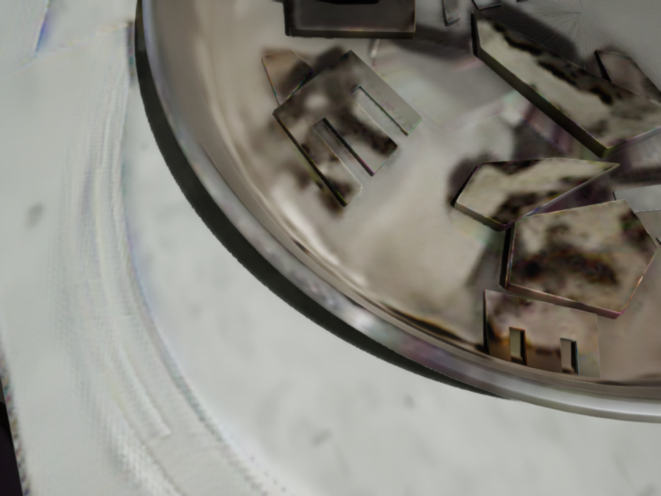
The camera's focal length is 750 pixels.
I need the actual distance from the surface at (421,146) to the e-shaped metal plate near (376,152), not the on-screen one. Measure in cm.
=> 1.3
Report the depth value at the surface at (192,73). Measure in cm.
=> 19.5
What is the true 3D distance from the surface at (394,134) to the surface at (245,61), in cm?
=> 4.7
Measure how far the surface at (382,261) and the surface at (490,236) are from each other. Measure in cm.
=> 2.8
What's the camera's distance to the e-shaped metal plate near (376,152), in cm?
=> 19.8
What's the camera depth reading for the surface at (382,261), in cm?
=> 18.8
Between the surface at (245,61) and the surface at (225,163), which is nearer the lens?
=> surface at (225,163)
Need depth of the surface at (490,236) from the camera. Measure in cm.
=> 19.1
